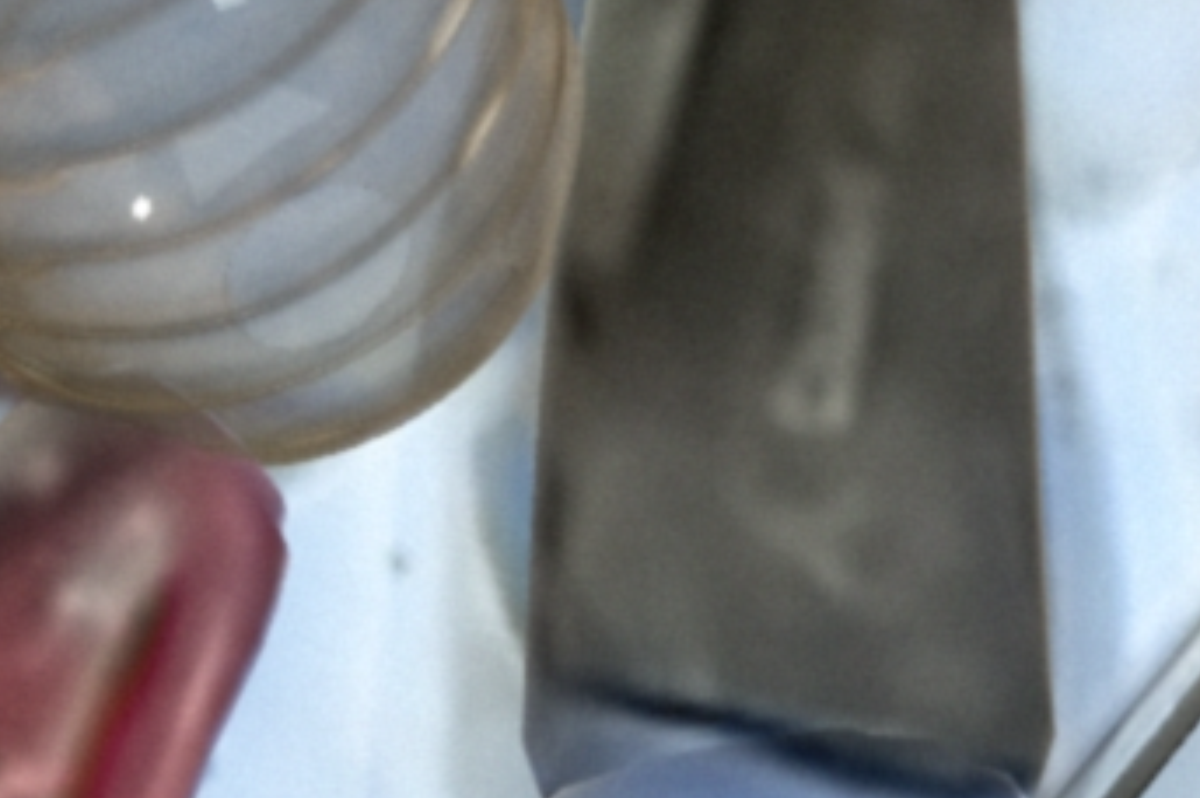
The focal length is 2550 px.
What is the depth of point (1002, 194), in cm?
21.0
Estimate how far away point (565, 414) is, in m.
0.205
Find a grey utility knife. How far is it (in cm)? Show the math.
Location: (708, 656)
Edge pixels: (524, 649), (1049, 629)
Apparent size = √((1049 − 524)² + (649 − 629)²) = 525 px
Real size ≈ 4.1 cm
Distance from the camera = focal length × real size ÷ apparent size = 2550 × 4.1 ÷ 525 = 19.9 cm
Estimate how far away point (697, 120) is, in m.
0.210
